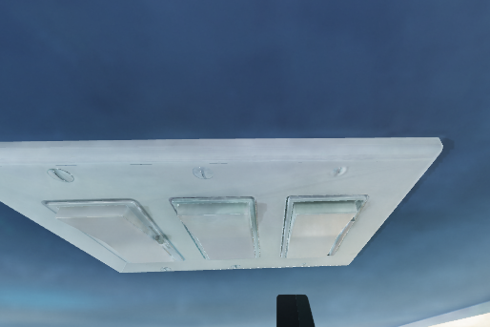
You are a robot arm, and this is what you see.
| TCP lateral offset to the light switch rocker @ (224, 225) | left: 2.9 centimeters |
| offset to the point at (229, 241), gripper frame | left: 3.0 centimeters; up: 2.2 centimeters; forward: 3.2 centimeters |
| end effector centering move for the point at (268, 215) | left: 1.0 centimeters; up: 3.8 centimeters |
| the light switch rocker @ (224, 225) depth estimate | 10.2 centimeters |
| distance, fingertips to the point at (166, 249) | 7.8 centimeters |
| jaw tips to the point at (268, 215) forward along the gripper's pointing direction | 1.6 centimeters |
